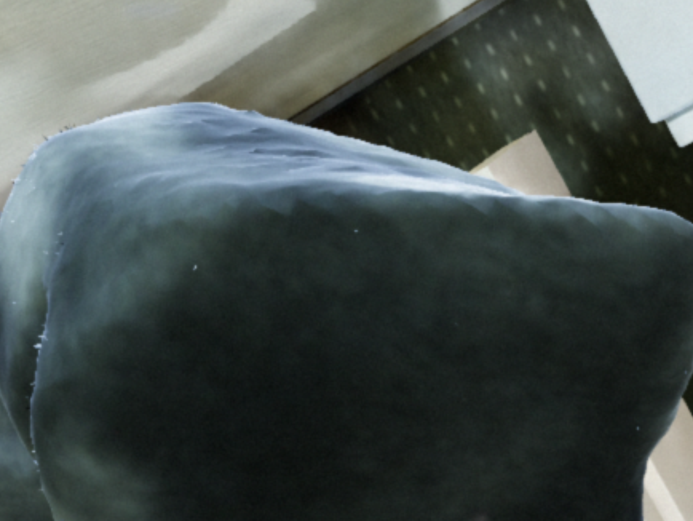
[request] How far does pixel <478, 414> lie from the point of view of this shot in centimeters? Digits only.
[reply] 13.0
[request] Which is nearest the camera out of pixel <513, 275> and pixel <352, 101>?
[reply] pixel <513, 275>
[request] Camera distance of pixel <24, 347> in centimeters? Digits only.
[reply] 13.6
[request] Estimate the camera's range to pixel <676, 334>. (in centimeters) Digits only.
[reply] 12.2
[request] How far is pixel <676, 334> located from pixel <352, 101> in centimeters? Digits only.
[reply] 96.7
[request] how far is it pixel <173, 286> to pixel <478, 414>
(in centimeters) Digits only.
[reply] 3.8
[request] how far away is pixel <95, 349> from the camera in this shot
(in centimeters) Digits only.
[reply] 12.3
